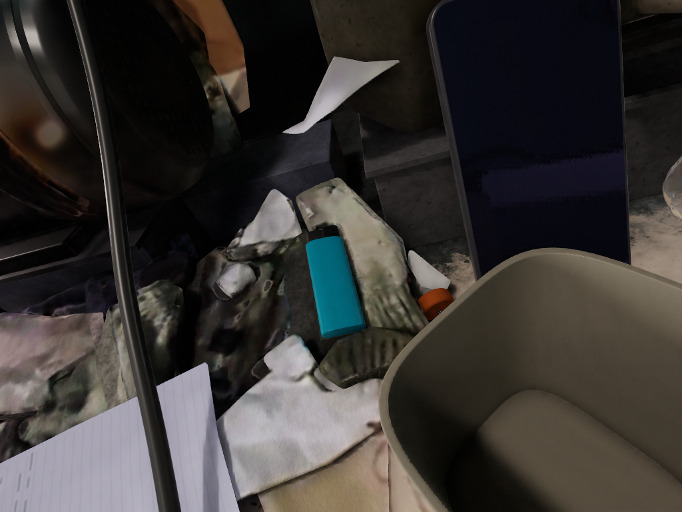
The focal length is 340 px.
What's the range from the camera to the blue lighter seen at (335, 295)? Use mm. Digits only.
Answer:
198
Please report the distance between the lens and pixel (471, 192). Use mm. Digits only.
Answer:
178
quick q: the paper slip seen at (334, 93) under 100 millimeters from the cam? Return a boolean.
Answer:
False
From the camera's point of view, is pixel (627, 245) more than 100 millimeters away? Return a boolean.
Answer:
True
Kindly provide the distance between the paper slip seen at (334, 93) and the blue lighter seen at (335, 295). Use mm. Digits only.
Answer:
117
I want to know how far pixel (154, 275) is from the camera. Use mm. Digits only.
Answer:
276
